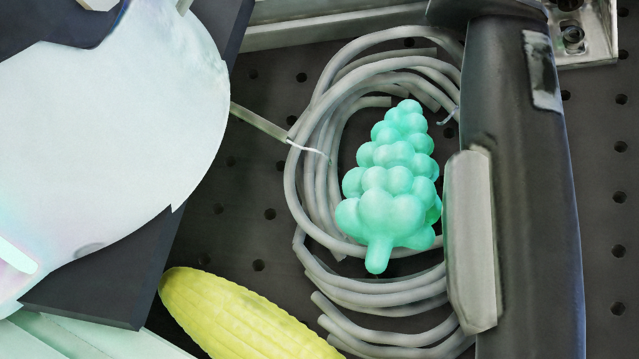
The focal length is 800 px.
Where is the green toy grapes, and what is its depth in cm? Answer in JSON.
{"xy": [390, 195], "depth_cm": 32.6}
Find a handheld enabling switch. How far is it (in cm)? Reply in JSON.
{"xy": [505, 240], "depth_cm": 29.8}
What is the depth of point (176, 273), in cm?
33.4
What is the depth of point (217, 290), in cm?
32.5
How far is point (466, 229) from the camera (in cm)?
30.2
